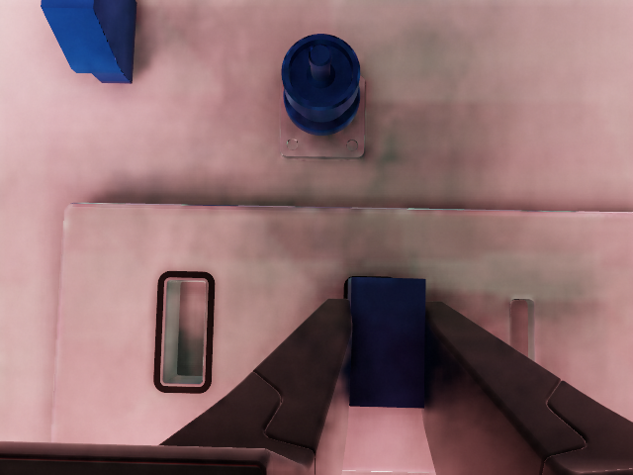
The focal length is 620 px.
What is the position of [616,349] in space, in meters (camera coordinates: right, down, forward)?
(0.056, 0.021, 0.116)

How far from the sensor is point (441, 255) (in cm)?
11.8

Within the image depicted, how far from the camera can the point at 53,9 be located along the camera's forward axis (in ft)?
0.348

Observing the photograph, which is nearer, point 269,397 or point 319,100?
point 269,397

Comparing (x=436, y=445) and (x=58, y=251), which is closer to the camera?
(x=436, y=445)

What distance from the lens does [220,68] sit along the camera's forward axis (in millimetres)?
131

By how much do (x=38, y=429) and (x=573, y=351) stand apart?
0.107 m

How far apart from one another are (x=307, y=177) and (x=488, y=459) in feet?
0.235

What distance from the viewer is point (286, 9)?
132 mm

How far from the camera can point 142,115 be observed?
13.0 cm

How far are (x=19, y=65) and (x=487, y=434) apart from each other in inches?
4.69

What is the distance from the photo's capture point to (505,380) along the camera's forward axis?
0.075 m

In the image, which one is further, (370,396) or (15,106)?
(15,106)

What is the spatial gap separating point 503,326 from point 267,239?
0.048 m

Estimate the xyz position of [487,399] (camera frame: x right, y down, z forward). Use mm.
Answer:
(20, 19, 72)

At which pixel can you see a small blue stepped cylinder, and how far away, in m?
(318,106), 0.102 m

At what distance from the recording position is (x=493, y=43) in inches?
5.13

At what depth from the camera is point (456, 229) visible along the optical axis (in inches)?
4.66
